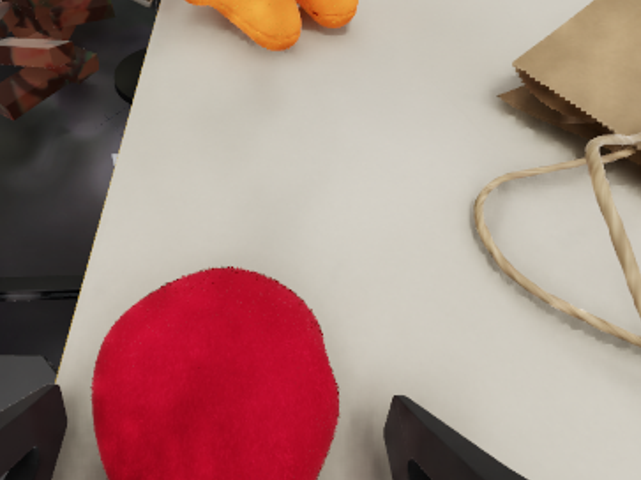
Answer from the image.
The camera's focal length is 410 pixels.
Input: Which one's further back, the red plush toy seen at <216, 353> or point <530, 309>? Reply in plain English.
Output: It's point <530, 309>.
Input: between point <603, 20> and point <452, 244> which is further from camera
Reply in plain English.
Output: Point <603, 20> is further away.
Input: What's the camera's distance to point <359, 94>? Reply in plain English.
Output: 9.1 inches.
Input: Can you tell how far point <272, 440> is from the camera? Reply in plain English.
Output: It's about 3.3 inches away.
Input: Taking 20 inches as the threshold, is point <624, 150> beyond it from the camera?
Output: no
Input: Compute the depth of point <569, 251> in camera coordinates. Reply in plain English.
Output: Approximately 7.2 inches.
